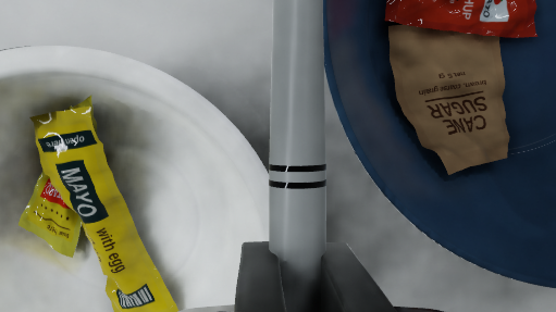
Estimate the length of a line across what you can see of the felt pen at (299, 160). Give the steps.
Physical span ≈ 1.1 cm
Opposite edges: (268, 160), (326, 160)
Span in the image = 326 - 268 = 58 px
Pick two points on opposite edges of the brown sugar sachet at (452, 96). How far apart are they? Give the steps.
Physical span ≈ 4.6 cm
Opposite edges: (398, 101), (502, 93)
Span in the image = √((502 - 398)² + (101 - 93)²) = 104 px
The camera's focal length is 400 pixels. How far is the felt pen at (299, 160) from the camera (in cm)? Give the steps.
Distance = focal length · physical span / span in the image = 400 · 1.1 / 58 = 7.6 cm
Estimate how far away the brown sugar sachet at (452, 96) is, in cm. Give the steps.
Distance = focal length · physical span / span in the image = 400 · 4.6 / 104 = 17.7 cm
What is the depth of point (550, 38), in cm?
17.1
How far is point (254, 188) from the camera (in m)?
0.130
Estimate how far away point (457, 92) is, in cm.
17.0
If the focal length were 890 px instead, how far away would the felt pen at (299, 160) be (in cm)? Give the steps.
Distance = focal length · physical span / span in the image = 890 · 1.1 / 58 = 16.9 cm
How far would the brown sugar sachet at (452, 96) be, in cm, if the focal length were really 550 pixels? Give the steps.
Distance = focal length · physical span / span in the image = 550 · 4.6 / 104 = 24.3 cm
